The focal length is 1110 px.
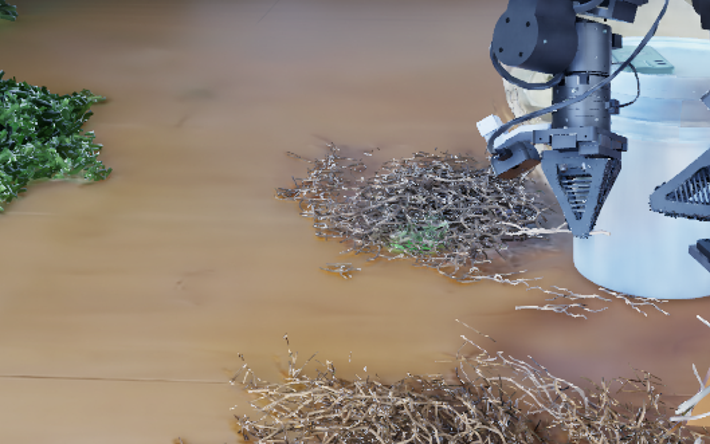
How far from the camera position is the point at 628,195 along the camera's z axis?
1.585 m

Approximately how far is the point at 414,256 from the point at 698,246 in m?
0.470

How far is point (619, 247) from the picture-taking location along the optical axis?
5.324ft

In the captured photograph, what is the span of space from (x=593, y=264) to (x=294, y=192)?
2.093 ft

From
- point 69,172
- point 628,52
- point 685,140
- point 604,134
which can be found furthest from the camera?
point 69,172

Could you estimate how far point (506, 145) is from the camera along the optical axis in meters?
1.121

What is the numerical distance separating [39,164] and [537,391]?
1.226 metres

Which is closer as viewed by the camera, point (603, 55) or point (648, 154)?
point (603, 55)

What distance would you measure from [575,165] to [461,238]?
28.64 inches

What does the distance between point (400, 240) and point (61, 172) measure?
79.1 cm

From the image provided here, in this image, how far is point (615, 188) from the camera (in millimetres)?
1597

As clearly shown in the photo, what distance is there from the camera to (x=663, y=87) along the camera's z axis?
150.2cm

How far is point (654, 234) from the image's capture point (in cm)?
158.8

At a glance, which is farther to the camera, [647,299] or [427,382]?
[647,299]

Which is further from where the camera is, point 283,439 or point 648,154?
point 648,154

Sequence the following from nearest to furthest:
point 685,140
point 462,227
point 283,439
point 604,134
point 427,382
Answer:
point 604,134
point 283,439
point 427,382
point 685,140
point 462,227

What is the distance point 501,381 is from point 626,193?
15.79 inches

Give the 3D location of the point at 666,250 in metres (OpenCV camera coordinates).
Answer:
(0.452, 0.041, 1.592)

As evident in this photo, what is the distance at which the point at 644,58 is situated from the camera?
1.630m

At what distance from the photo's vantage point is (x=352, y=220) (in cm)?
186.7

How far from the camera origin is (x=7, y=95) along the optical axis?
2.424 metres

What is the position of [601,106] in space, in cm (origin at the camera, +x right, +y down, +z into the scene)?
(23.8, -11.1, 106.1)

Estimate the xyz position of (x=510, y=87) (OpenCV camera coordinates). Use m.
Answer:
(0.344, -0.296, 2.438)
